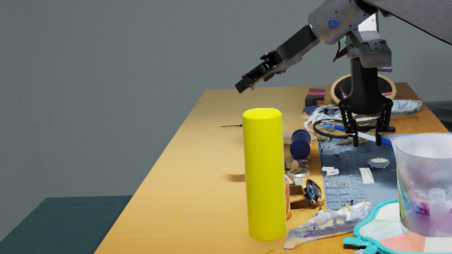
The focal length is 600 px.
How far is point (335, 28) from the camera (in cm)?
82.9
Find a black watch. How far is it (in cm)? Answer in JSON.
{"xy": [313, 193], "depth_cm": 88.6}
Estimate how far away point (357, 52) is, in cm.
100.6
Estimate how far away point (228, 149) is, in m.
1.189
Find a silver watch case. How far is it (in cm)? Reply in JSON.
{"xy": [384, 163], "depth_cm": 103.3}
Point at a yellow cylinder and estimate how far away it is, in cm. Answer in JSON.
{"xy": [260, 220], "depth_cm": 77.7}
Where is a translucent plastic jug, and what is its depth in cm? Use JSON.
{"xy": [436, 184], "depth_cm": 72.6}
